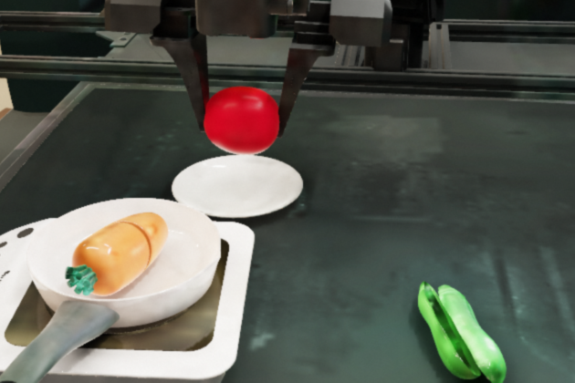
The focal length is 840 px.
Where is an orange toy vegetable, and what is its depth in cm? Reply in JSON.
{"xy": [115, 267], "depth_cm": 44.9}
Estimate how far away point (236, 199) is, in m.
0.631
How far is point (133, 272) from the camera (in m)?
0.461
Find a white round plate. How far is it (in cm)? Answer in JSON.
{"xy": [278, 186], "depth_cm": 64.3}
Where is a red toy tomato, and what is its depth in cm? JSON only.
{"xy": [227, 117], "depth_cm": 56.7}
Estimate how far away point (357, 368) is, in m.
0.459
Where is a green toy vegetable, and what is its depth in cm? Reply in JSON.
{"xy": [492, 357], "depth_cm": 43.6}
